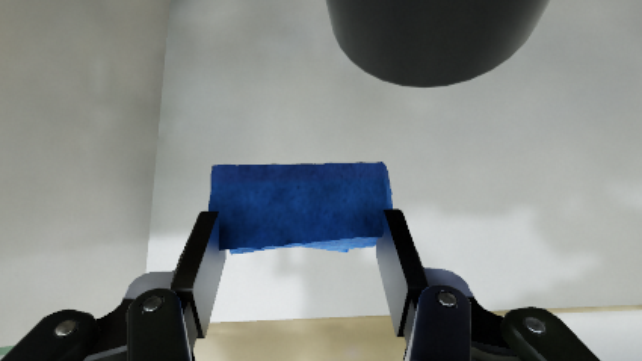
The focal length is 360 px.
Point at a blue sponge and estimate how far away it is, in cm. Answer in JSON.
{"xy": [307, 195], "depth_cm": 12.2}
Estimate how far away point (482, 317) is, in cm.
8.7
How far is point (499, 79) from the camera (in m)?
0.47
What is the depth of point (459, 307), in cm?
8.3
